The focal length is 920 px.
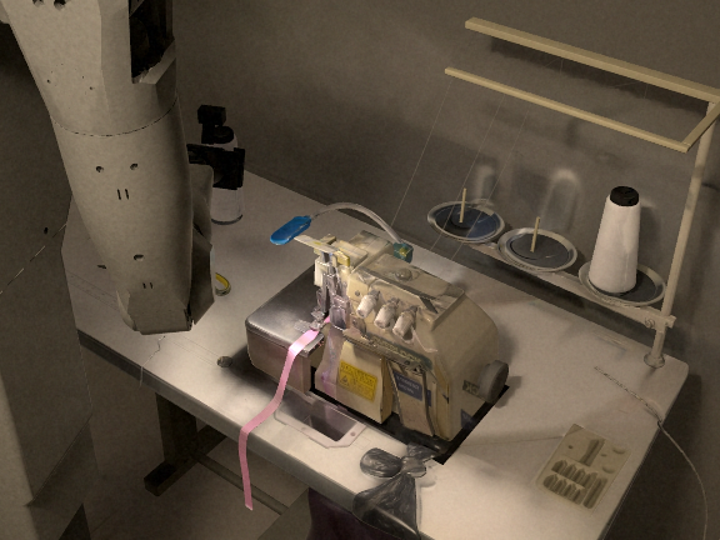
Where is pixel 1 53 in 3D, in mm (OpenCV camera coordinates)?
(-334, -202, 860)

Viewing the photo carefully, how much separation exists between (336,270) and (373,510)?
34.6 centimetres

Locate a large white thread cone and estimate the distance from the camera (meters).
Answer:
(610, 246), 1.440 meters

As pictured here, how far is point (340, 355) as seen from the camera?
53.87 inches

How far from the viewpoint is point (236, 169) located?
1.56 m

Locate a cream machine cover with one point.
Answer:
(336, 374)

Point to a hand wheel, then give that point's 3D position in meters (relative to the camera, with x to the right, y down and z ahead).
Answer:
(491, 380), at (0.192, 0.161, 1.344)

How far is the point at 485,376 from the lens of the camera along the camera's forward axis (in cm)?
134.9

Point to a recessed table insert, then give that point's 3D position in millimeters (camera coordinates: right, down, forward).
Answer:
[331,436], at (-44, 259, 1434)

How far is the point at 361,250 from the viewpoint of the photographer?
4.455 ft

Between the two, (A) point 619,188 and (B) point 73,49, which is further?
(A) point 619,188

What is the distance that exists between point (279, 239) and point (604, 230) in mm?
518

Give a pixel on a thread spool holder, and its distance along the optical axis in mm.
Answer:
[534,253], 1586 mm

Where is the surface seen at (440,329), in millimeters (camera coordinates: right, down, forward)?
(113, 83, 1299)

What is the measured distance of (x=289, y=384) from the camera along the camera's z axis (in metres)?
1.42

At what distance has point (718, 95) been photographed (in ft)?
4.09

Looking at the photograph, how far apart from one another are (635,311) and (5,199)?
0.99m

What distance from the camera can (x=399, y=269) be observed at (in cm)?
134.1

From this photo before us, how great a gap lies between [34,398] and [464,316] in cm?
60.3

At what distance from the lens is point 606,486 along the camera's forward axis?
1.32 meters

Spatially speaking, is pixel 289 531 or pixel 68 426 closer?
pixel 68 426

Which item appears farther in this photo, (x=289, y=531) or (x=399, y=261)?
(x=289, y=531)
